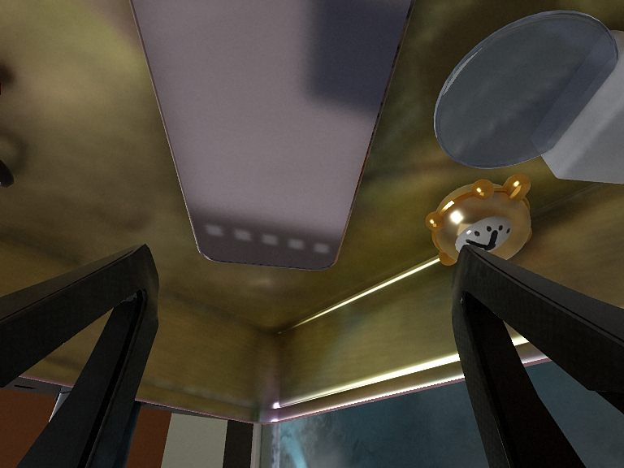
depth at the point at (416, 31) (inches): 4
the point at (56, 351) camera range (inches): 7
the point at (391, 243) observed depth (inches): 8
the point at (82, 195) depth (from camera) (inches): 6
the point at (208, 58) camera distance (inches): 4
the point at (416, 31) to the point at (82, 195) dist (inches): 6
